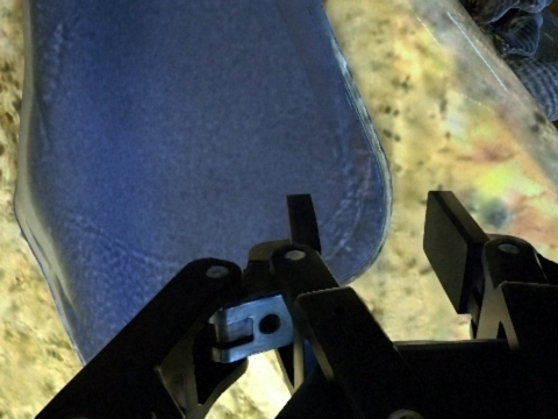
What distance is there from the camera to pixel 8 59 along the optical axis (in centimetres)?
24.7

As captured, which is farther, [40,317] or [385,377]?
[40,317]

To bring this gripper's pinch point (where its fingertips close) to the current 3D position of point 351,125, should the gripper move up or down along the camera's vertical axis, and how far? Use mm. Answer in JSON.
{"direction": "up", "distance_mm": 34}

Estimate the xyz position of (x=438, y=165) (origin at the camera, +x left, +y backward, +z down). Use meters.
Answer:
(-0.057, -0.191, -0.016)

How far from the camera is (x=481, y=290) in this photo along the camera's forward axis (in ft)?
0.426

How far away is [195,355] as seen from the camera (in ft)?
0.422

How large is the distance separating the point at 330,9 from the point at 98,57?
9.8 centimetres

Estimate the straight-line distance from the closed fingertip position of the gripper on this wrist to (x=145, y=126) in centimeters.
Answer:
10.7

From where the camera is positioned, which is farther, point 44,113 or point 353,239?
point 44,113

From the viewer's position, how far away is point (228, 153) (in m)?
0.217

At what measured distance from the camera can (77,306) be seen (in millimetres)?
271

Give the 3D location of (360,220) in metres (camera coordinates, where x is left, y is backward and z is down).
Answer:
(-0.031, -0.205, 0.004)

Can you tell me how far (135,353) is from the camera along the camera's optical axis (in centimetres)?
9.6

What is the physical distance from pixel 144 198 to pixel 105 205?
21 millimetres

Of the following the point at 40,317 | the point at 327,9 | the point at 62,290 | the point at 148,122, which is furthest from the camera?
the point at 40,317

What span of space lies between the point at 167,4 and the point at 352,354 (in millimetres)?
166

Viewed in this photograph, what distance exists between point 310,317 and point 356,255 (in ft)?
0.379

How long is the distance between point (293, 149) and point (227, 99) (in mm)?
33

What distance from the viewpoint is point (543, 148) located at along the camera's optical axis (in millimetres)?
180

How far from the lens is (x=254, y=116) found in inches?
8.18

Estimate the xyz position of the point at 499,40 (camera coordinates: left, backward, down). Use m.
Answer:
(-0.105, -0.253, -0.081)

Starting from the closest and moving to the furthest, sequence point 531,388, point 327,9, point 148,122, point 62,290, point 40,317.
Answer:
point 531,388 → point 327,9 → point 148,122 → point 62,290 → point 40,317

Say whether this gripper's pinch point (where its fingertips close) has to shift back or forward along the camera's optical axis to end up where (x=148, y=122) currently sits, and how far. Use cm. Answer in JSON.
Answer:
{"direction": "forward", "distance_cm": 5.2}

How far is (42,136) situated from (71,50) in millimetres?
44

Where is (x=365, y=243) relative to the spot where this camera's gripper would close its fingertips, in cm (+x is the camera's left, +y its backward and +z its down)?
(-0.5, -3.4, 1.0)

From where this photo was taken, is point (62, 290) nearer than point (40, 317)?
Yes

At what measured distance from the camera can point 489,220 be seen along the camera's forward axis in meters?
0.191
